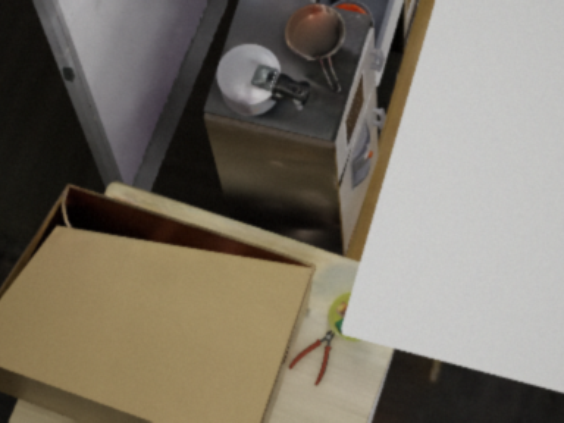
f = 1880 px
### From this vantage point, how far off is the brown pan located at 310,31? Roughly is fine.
401 cm.

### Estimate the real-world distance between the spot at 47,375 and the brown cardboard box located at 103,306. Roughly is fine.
19 cm.

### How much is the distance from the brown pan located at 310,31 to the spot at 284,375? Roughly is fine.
81 cm.

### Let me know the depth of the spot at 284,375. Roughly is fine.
429 cm.

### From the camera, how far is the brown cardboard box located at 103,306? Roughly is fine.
406 cm.

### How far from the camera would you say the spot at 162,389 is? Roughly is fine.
399 cm.

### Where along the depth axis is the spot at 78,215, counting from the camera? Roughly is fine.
415 cm.

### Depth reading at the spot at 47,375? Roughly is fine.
402 cm.

